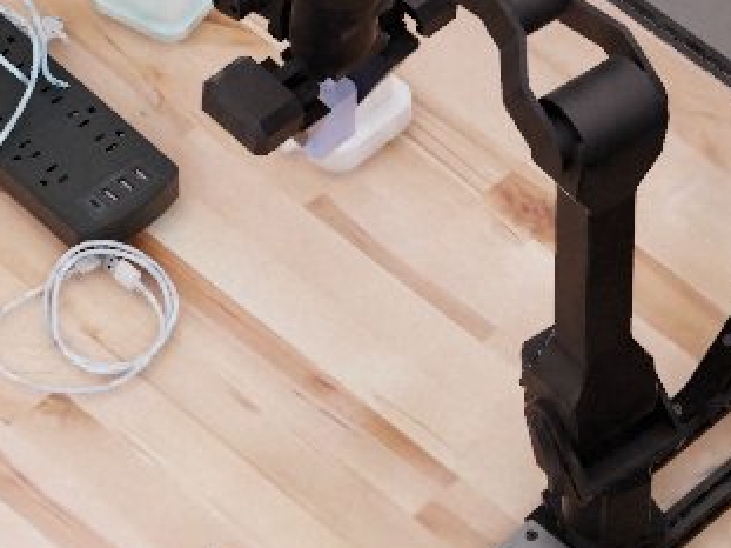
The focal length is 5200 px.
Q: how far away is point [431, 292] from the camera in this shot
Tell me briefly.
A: About 3.60 meters from the camera.
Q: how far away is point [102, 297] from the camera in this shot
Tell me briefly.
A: About 3.60 meters from the camera.
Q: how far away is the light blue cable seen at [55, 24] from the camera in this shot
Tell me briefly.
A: About 3.74 meters from the camera.
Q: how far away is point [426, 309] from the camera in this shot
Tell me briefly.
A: About 3.59 meters from the camera.
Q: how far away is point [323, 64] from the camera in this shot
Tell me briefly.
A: About 3.40 meters from the camera.
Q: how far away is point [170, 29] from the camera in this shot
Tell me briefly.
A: About 3.74 meters from the camera.
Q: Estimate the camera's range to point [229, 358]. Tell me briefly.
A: Its depth is about 3.56 meters.
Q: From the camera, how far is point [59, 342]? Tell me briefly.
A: Point [59, 342] sits about 3.56 meters away.
